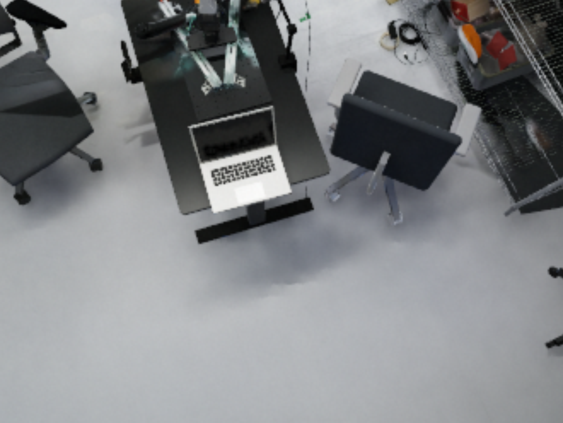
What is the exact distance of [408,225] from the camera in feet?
9.254

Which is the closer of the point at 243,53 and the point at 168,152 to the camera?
the point at 168,152

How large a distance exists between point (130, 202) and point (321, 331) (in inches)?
45.91

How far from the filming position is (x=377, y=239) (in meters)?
2.793

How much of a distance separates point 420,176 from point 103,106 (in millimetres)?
1773

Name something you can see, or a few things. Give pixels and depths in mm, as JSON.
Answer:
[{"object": "laptop", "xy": [253, 176], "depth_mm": 2128}]

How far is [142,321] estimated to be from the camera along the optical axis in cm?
263.6

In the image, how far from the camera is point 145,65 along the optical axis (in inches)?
90.24

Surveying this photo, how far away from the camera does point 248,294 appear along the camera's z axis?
2688mm

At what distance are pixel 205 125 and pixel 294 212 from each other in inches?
36.58

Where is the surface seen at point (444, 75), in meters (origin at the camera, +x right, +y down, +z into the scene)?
(0.882, -0.730, 2.983)

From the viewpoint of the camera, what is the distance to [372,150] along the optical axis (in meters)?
2.153

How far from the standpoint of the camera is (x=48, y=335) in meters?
2.608

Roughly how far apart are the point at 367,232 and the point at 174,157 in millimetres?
1114

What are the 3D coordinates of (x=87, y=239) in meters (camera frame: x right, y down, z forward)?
(-0.958, 0.142, 2.768)

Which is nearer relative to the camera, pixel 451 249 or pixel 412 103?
pixel 412 103

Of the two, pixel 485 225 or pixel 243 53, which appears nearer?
pixel 243 53

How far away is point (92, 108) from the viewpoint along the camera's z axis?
3.014 meters
